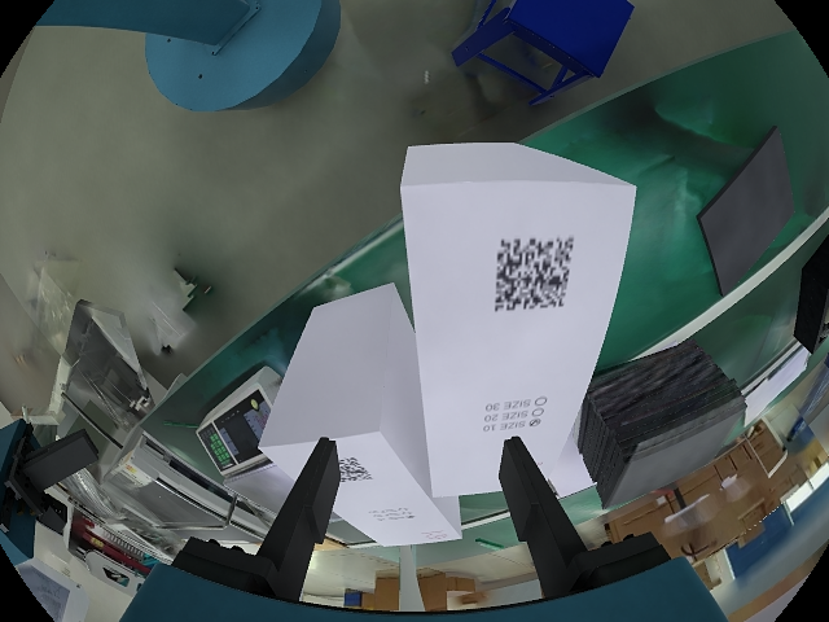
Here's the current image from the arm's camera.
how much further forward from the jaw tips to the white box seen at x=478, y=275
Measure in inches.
1.3 in
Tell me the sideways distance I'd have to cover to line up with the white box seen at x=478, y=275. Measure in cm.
2.7 cm to the right
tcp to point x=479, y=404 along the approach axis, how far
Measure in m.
0.065 m
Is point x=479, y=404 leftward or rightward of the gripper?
Right
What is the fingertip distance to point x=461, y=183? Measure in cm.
11.9 cm
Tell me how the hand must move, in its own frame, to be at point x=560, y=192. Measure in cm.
6.1 cm to the right; 11.6 cm up; 2.0 cm forward
